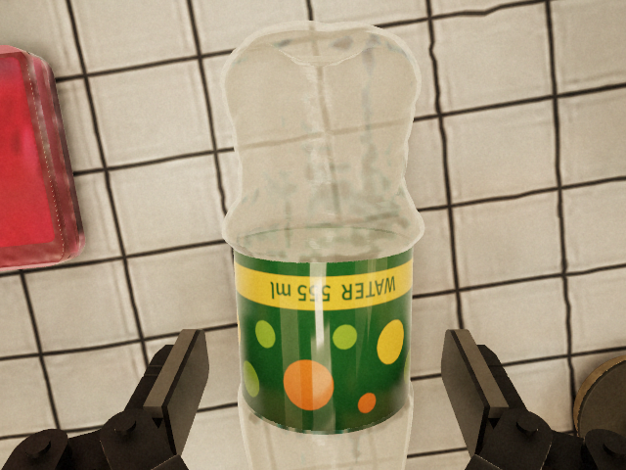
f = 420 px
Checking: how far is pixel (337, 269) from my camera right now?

The estimated depth of pixel (337, 269) from the camera is 116 millimetres.

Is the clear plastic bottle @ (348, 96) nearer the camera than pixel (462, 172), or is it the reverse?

Comparing the clear plastic bottle @ (348, 96) and pixel (462, 172), the smaller distance from the camera belongs to the clear plastic bottle @ (348, 96).

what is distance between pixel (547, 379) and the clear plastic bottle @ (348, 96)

In the real scene, pixel (547, 379) and the clear plastic bottle @ (348, 96) are separated by 163 millimetres, point to point.

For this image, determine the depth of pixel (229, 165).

The scene depth at pixel (229, 165) is 178 millimetres.

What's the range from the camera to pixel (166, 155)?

Pixel (166, 155) is at a depth of 177 millimetres.

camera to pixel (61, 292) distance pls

The estimated depth of pixel (61, 292) from the camera is 187 millimetres.

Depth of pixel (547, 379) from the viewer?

The camera sees pixel (547, 379) at a depth of 189 millimetres.

